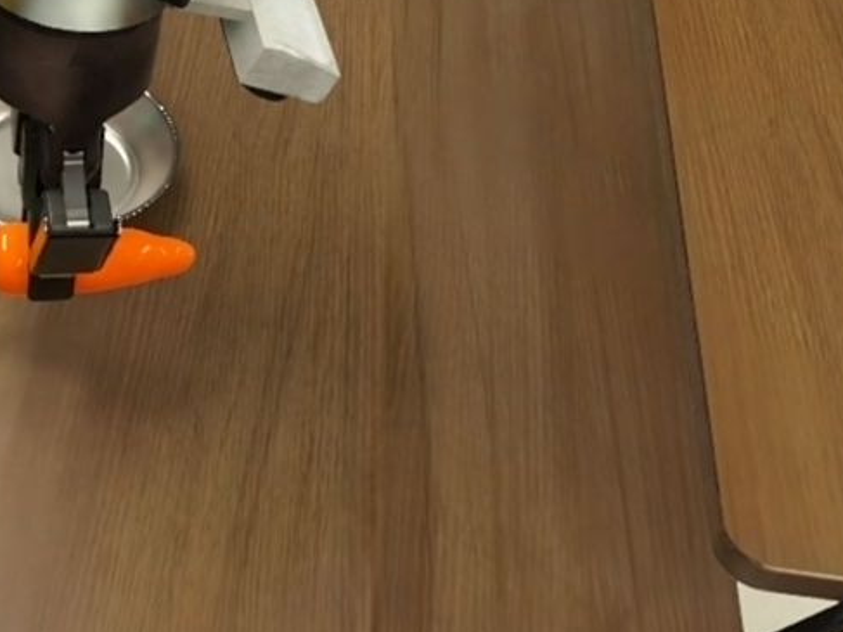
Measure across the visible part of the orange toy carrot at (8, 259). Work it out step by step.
Physical size ≈ 3.3 cm
Edge pixels: (8, 223), (8, 293)
Size in the image = 293 − 223 = 70 px
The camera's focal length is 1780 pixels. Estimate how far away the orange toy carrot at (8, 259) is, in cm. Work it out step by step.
Depth = focal length × physical size ÷ size in the image = 1780 × 3.3 ÷ 70 = 83.9 cm
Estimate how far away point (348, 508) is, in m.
0.835
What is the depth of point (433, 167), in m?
1.017
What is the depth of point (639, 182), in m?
1.035
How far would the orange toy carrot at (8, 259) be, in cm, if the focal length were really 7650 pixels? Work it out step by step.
Depth = focal length × physical size ÷ size in the image = 7650 × 3.3 ÷ 70 = 360.6 cm
